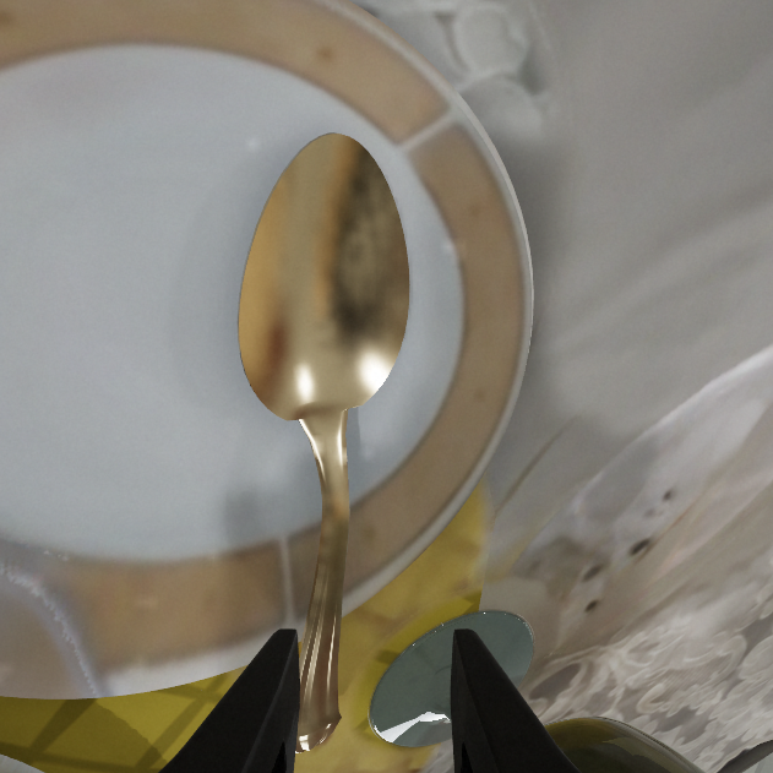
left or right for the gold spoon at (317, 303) left
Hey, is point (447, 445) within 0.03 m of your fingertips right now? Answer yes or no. no
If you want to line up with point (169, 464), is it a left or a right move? left
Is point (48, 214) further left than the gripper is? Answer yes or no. yes
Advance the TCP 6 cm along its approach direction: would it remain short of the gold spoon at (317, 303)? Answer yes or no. no
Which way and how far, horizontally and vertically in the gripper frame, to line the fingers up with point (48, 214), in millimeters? 52 left; 63 up
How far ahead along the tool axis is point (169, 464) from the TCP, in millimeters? 41
